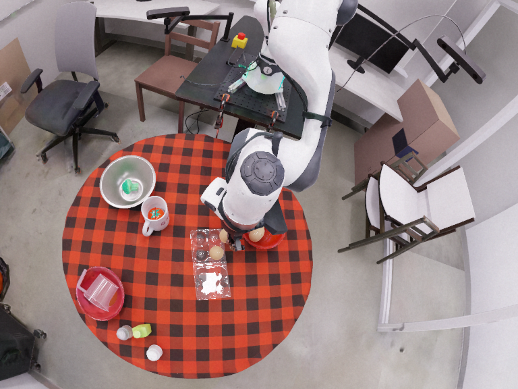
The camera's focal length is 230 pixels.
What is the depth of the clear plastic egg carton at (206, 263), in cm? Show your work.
Real size ≈ 10.6 cm
Edges: (192, 265), (226, 262)
Size in pixels = √((226 − 192)² + (265 − 262)²) = 34 px
Depth = focal length × real size / size in pixels = 230 × 10.6 / 34 = 71.7 cm
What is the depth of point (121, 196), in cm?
71.1
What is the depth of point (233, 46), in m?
1.096
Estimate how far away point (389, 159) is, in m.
1.672
